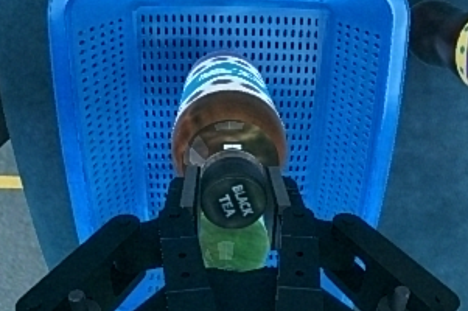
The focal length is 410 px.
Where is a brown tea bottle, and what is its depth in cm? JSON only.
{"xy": [229, 80], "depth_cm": 24.0}
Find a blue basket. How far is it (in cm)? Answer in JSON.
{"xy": [129, 0], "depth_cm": 35.9}
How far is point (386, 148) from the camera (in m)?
0.315
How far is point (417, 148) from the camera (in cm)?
43.1
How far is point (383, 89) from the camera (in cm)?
29.8
